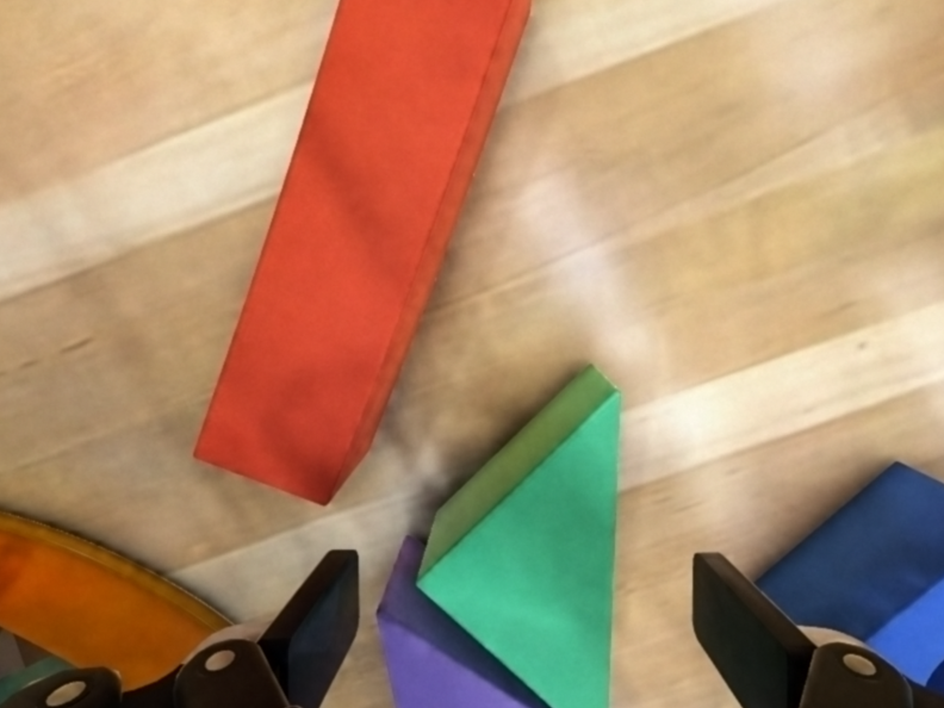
Q: in the end effector's frame, how should the end effector translate to align with point (88,517) (mm)? Answer in JSON. Use signs: + is right and down.
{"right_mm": -150, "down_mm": -1}
Relative to the claw's center line in the wrist camera, how far up or down is point (235,107) (mm)? Answer in JSON. Use signs: + is down.
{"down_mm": -134}
lateral offset of point (235,107) from the gripper fingers (mm)? Answer in JSON. Count right as positive.
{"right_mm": -89}
Range to point (88,517) (mm)? Answer in JSON.
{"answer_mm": 156}
Along the line the hand is pointing, how far ahead of the fingertips does point (235,107) lie (mm)? Answer in JSON.
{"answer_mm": 11}
